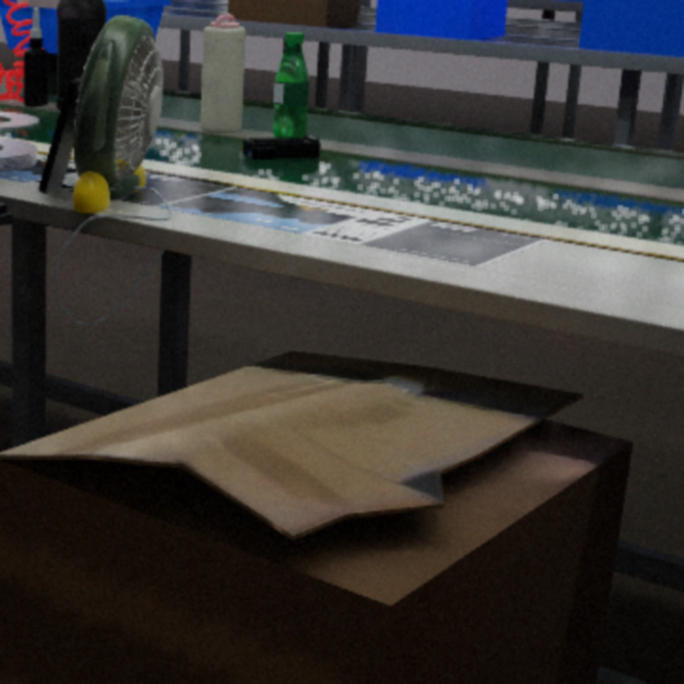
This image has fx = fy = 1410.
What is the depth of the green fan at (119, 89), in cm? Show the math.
Actual span ≈ 23.6 cm
Edge pixels: (109, 204), (127, 15)
Span in the image = √((127 - 109)² + (204 - 15)²) = 190 px
Depth = focal length · actual span / span in the image = 1410 · 23.6 / 190 = 175.1 cm
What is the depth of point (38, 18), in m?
2.60
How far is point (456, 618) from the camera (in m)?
1.16
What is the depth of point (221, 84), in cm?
236.1
